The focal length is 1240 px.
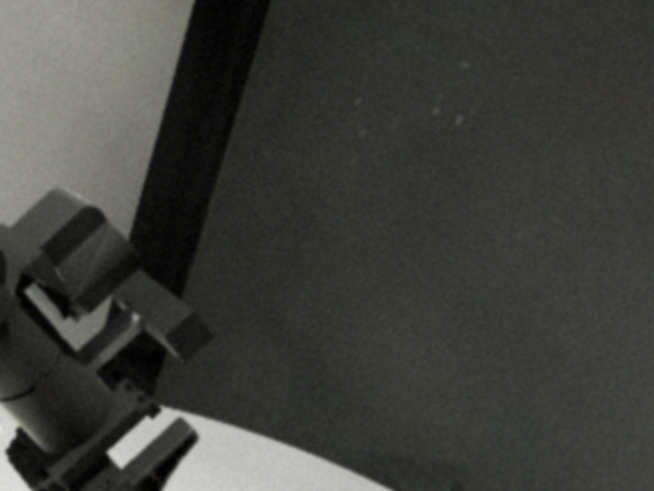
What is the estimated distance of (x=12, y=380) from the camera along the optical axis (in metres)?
0.74

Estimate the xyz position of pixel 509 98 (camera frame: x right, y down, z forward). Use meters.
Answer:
(0.243, -0.195, 1.673)

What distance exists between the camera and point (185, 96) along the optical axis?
79.38 inches

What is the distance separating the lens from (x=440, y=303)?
67.93 inches

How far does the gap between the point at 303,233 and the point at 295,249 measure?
29 millimetres

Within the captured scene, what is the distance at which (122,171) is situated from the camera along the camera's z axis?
6.483 ft

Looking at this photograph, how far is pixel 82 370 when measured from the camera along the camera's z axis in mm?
772

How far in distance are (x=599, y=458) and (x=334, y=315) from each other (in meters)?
0.50

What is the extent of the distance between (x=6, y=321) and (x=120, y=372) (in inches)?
4.63

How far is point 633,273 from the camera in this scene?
1.52m

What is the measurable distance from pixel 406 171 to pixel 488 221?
0.17 metres

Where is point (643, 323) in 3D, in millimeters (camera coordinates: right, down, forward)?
(382, 94, 1499)

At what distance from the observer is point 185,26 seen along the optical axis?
196.5 cm

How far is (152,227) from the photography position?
2060 millimetres

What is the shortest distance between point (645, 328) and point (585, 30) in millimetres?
390

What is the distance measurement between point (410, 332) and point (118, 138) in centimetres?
56.3

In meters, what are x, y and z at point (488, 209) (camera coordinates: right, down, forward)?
(0.217, -0.048, 1.681)

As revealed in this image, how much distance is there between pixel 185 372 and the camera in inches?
82.91
